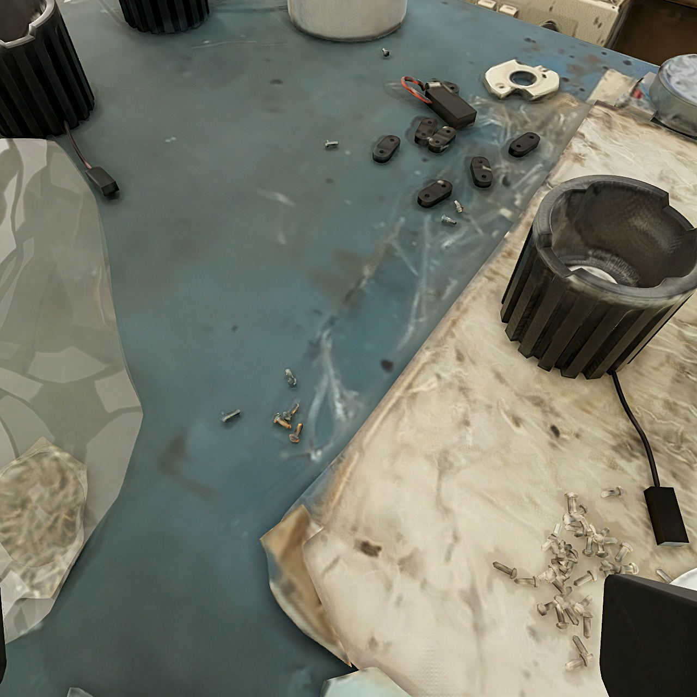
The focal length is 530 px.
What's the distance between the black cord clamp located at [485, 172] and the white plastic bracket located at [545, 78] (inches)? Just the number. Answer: 4.1
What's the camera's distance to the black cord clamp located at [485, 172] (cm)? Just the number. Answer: 28.7
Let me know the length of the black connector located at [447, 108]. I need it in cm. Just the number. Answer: 4.5
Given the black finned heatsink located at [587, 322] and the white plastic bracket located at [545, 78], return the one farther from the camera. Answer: white plastic bracket
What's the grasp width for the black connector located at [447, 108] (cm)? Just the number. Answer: 1.7
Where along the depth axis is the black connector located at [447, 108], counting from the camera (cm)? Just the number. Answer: 31.1
